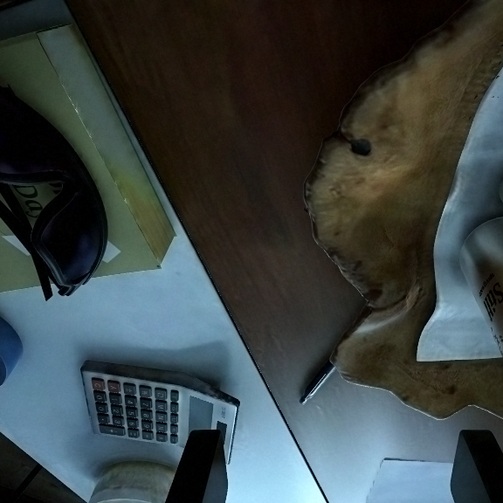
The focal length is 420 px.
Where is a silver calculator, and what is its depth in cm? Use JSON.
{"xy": [186, 397], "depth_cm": 37.8}
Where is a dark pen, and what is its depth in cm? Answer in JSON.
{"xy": [315, 382], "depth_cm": 37.6}
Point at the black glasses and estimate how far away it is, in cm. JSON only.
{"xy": [3, 143], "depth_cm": 19.7}
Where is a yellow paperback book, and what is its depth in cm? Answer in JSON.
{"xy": [58, 69], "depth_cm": 20.1}
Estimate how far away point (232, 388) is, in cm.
39.5
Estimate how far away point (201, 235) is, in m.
0.297
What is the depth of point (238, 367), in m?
0.378
